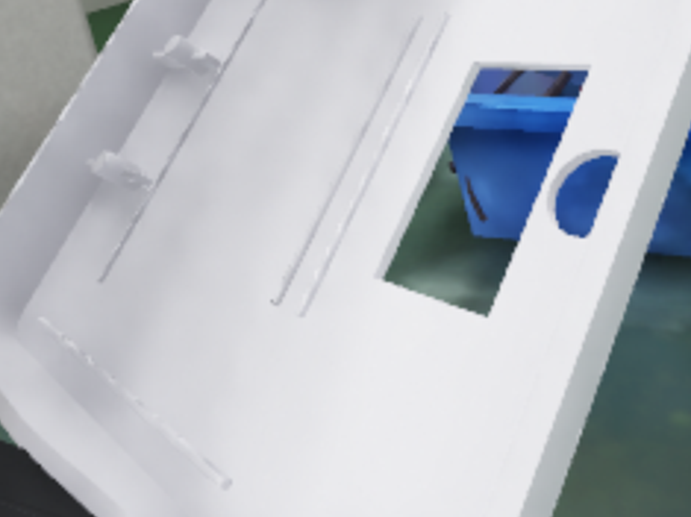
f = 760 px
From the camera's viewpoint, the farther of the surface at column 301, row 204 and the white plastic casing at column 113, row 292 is the white plastic casing at column 113, row 292.
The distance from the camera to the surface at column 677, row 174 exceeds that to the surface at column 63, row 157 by 148 millimetres.
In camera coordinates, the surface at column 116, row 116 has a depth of 111 millimetres.
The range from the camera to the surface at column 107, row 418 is 83 millimetres.
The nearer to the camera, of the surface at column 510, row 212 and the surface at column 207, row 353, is the surface at column 207, row 353.
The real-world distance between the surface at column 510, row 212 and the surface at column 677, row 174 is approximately 70 millimetres.
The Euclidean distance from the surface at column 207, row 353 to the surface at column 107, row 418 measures 15 millimetres.
